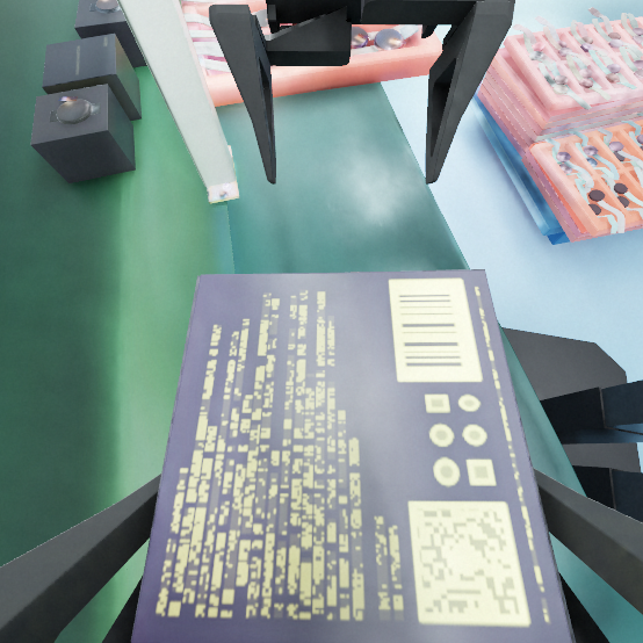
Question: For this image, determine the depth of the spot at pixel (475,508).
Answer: 7.1cm, roughly.

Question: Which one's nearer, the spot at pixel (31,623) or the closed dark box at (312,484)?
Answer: Should be the spot at pixel (31,623).

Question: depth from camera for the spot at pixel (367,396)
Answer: I'd say 8.3cm.

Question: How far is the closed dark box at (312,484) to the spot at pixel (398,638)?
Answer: 3.3cm or so.

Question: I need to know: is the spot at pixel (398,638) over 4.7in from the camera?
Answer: No

